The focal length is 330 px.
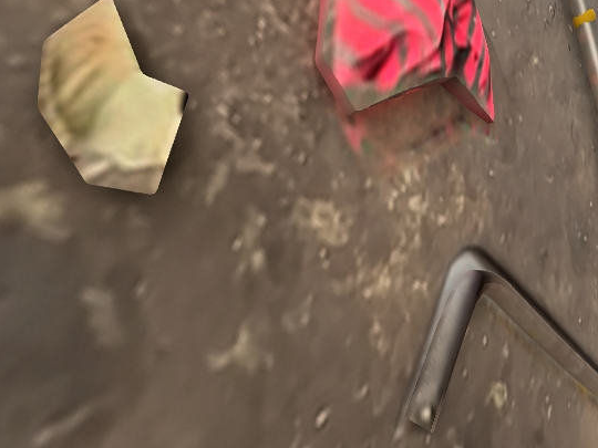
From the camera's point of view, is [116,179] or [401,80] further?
[401,80]

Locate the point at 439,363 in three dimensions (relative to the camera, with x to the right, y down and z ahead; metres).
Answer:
(0.075, 0.074, 0.174)

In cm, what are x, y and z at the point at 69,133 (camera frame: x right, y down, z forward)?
(-7.2, -2.9, 10.5)

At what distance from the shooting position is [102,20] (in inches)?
4.41

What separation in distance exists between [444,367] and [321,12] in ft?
0.625

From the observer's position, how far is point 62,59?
10.8 cm

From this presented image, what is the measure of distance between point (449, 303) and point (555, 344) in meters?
0.106

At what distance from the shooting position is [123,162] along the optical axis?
10.7cm

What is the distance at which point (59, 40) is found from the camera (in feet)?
0.357

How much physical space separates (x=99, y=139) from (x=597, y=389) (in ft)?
1.218

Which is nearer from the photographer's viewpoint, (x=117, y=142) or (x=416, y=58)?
(x=117, y=142)

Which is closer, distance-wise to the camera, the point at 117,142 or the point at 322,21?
the point at 117,142

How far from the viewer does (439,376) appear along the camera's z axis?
6.77 inches

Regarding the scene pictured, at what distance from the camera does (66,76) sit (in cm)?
10.7

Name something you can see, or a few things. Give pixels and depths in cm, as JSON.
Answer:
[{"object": "small yellowish fragment", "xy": [117, 126], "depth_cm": 10.7}, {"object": "red black curved wedge", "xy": [422, 8], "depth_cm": 16.6}]

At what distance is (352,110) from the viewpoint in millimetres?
158

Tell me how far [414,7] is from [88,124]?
159 mm

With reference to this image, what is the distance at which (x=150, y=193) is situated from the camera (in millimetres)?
109
